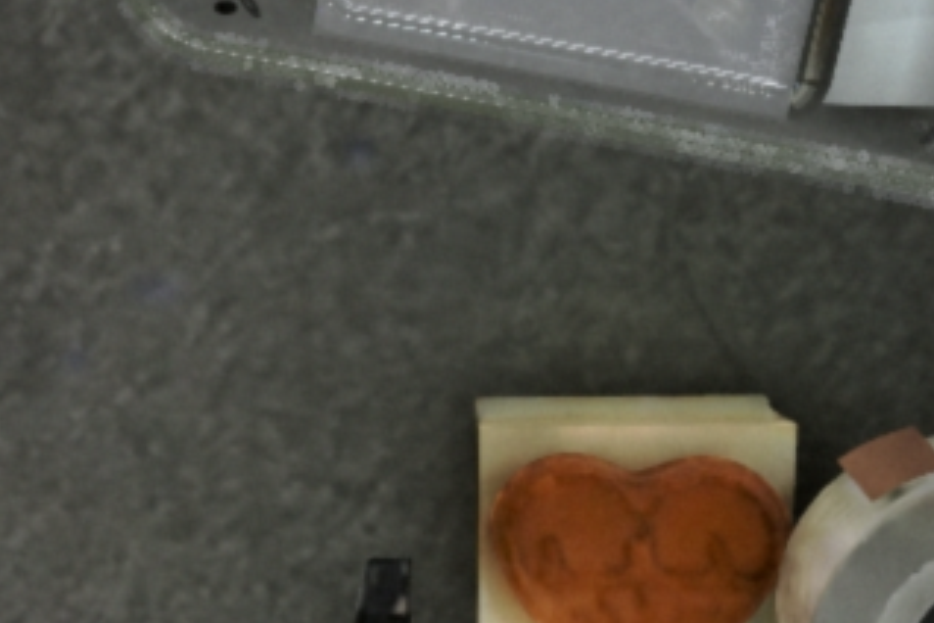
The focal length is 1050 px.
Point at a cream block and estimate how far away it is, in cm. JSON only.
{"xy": [659, 548], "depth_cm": 16.7}
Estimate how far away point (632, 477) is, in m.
0.165
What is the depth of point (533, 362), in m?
0.184
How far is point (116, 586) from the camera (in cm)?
19.2
